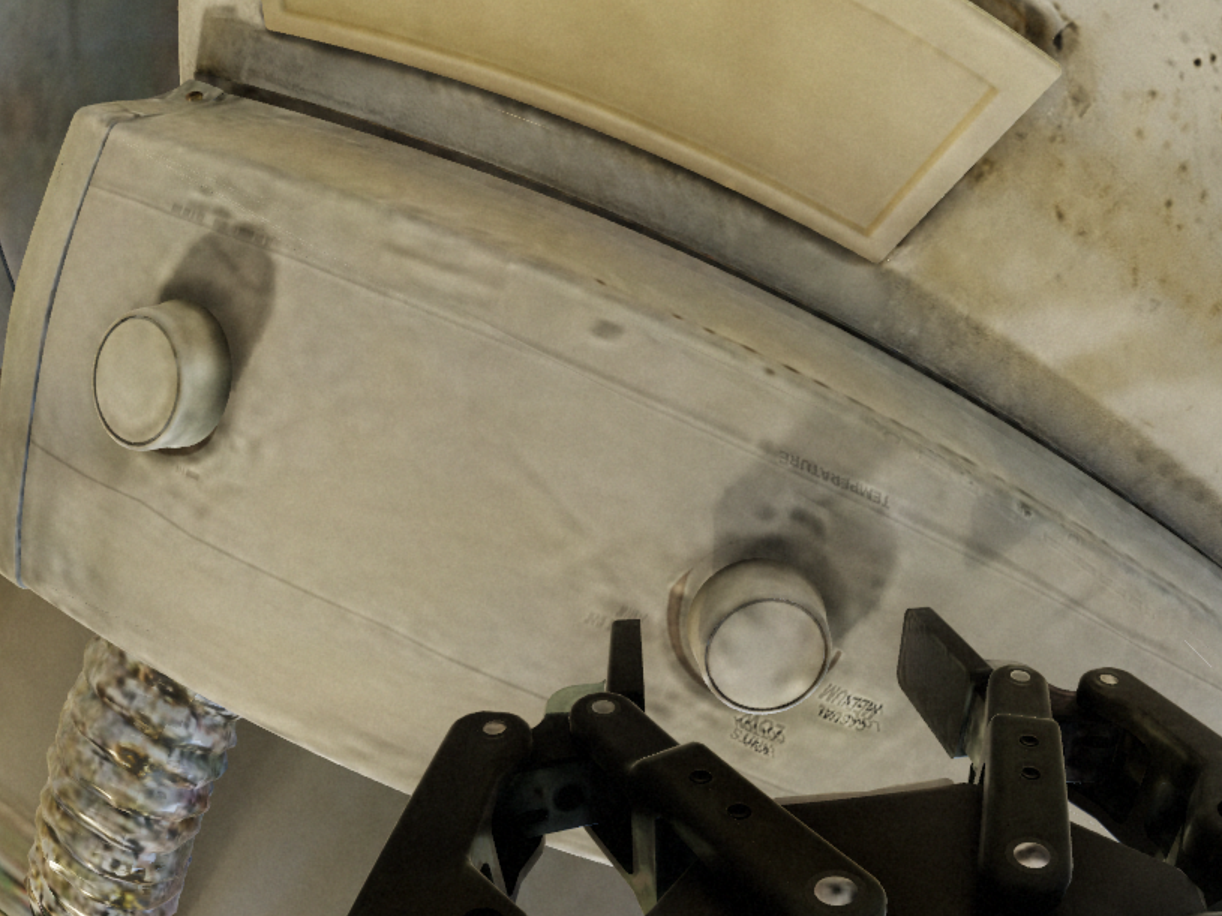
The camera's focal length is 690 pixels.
### What width must the gripper clear to close on the dryer control knob at x=750, y=622?
3.5 centimetres.

### Estimate the camera's range to the dryer control knob at x=750, y=622.
16.7 centimetres.

